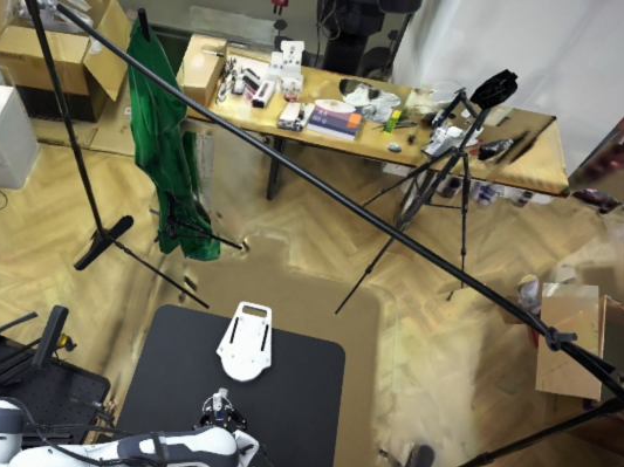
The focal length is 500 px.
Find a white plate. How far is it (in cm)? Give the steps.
Pixel: (247, 336)
Opposite edges: (242, 382), (245, 302)
Size in pixels = sqrt((245 - 242)^2 + (382 - 302)^2) = 80 px
Physical size: about 28.5 cm
Distance = focal length * physical size / size in pixels = 500 * 28.5 / 80 = 178.1 cm
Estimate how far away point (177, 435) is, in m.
0.948
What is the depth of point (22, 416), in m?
0.865
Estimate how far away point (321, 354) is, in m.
1.746
